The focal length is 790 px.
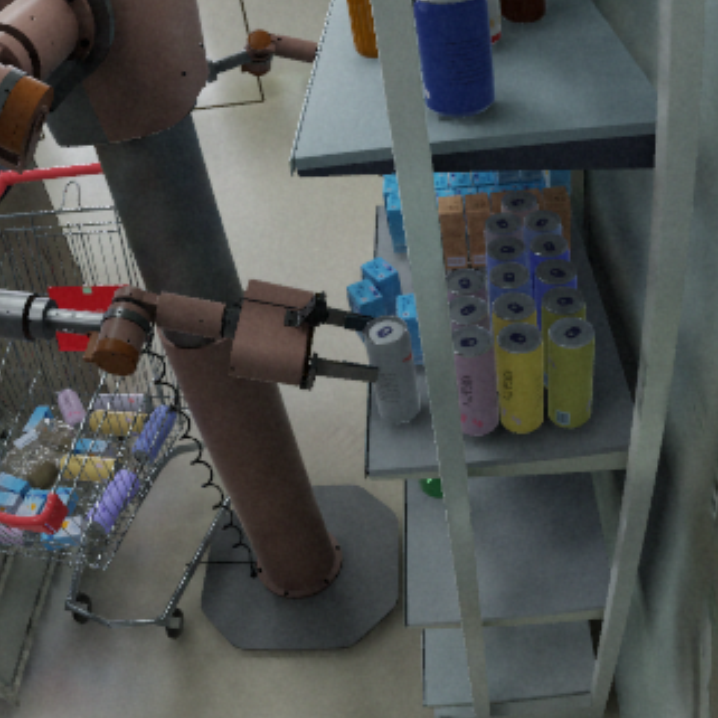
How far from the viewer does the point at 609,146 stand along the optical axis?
645 mm

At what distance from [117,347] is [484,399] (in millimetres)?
426

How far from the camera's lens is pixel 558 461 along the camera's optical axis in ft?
3.076

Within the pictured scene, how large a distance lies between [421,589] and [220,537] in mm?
837

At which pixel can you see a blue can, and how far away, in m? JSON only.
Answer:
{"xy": [441, 7], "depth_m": 0.604}

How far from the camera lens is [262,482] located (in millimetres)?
1534

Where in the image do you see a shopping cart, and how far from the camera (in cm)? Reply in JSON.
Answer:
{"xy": [83, 611], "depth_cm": 176.1}

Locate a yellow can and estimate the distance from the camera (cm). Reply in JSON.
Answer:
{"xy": [520, 361], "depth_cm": 86.6}

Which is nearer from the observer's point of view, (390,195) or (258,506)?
(390,195)

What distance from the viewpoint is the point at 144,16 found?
0.873 m

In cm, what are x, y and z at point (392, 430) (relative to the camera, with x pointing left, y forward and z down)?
(-4.2, 99.9, 9.1)

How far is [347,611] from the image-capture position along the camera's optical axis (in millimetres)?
1763

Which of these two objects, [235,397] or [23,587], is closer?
[235,397]

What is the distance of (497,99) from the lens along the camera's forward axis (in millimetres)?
697

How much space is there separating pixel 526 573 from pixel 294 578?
0.682 metres

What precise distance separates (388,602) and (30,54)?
141.9 cm

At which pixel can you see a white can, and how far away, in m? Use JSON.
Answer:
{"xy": [397, 370], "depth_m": 0.934}

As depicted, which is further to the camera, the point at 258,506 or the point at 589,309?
the point at 258,506

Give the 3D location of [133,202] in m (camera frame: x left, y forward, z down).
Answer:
(0.337, 1.114, -0.226)

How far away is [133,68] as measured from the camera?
0.904 meters

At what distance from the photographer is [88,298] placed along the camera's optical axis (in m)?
1.691
